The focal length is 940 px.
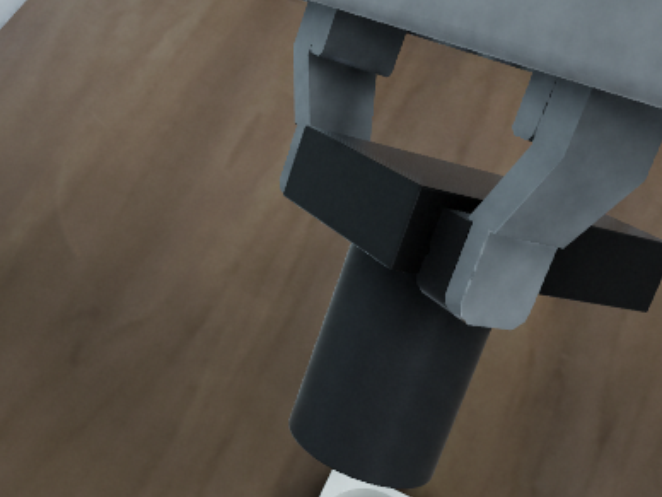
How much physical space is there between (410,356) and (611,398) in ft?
0.894

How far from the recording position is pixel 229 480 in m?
0.412

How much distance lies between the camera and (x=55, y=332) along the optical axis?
44.6cm

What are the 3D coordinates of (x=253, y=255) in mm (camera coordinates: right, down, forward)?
(-40, 3, 474)

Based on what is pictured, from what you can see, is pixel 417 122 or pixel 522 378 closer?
pixel 522 378

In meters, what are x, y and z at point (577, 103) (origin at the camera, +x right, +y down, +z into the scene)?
(0.040, -0.023, 0.153)

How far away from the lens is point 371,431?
20.2 cm

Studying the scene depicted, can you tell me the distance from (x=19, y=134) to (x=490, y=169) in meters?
0.258

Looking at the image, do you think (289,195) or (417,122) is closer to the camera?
(289,195)

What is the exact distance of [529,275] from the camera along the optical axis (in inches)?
6.93

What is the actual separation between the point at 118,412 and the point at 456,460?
15.5 cm

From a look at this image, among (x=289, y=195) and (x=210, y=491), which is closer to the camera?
(x=289, y=195)

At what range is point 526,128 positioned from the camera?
0.529ft

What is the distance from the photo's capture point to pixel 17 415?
0.423 m

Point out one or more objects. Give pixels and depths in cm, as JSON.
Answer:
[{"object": "dark grey peg", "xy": [425, 362], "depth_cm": 19.9}]

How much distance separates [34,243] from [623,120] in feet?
1.225

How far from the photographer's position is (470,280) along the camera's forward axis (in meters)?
0.169

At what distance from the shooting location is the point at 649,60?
0.134 m
